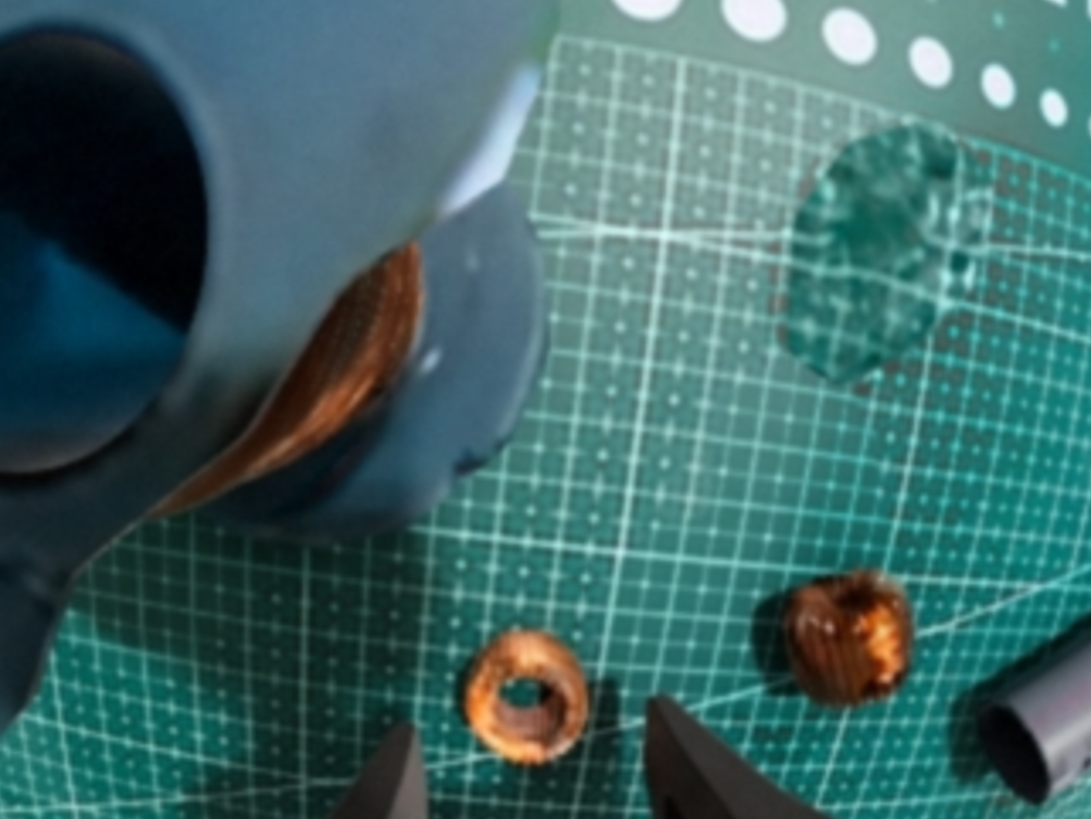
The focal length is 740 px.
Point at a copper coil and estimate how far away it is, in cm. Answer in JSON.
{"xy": [565, 722], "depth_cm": 10.9}
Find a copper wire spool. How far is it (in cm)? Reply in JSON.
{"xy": [280, 22], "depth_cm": 3.6}
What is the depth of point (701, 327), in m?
0.11
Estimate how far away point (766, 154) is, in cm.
10.6
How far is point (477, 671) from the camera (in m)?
0.11
